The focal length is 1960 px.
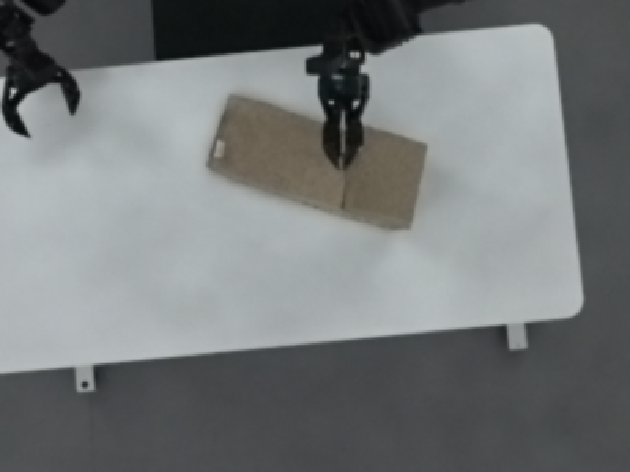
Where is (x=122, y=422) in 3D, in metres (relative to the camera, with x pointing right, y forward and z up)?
(-0.457, 4.661, -0.442)

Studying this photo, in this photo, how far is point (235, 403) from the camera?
4656mm

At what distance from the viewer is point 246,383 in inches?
183.50

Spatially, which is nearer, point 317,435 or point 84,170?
point 84,170

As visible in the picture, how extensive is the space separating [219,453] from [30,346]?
2.853ft

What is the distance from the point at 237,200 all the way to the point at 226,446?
92.1cm

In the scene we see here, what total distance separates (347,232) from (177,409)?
3.117 ft

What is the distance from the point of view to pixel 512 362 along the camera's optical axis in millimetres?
4642

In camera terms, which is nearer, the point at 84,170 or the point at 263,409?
the point at 84,170

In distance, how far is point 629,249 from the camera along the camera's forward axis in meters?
4.664

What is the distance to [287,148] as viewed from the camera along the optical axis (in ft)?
12.858

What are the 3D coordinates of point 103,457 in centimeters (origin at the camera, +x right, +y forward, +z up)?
(-50.0, 465.2, -52.3)

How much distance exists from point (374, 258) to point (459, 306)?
0.631 ft

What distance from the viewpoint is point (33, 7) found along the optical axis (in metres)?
3.754

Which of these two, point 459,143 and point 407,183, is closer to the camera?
point 407,183

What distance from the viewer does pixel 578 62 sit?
4.726 meters

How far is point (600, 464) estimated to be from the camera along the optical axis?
15.105 feet
